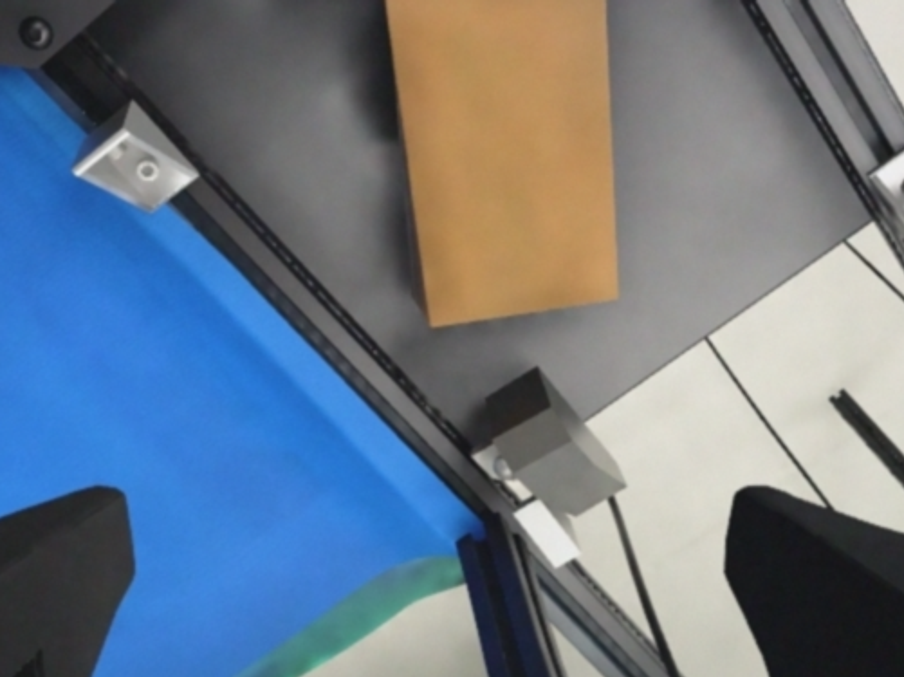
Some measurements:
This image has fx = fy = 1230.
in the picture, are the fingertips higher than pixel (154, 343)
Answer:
No.
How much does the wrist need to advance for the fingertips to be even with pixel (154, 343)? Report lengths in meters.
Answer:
0.276 m.
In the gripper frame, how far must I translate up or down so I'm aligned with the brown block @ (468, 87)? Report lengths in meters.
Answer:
0.038 m up.
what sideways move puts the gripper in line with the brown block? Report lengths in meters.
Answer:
0.014 m to the right.
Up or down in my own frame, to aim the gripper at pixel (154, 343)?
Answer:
Down.
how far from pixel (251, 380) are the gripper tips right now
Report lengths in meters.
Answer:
0.288 m.
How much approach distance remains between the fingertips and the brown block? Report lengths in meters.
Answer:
0.246 m.
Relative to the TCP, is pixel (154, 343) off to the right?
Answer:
No.
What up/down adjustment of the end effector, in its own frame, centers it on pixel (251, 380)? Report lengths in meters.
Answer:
0.058 m down.
